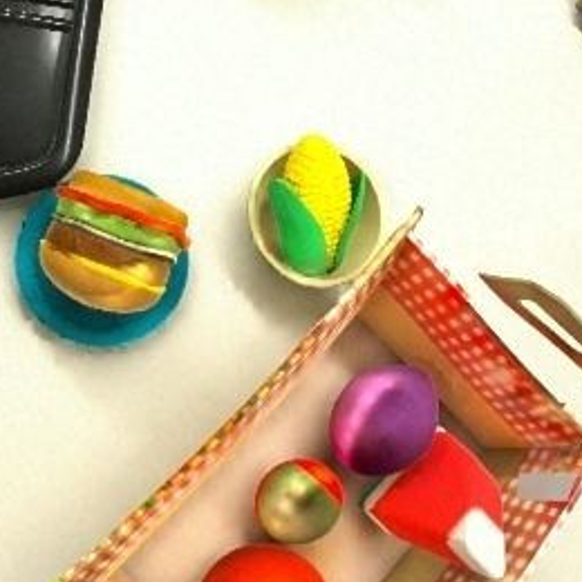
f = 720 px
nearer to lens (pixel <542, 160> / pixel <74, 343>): pixel <74, 343>
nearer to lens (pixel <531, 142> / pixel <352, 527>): pixel <352, 527>
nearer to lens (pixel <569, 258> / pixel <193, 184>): pixel <193, 184>
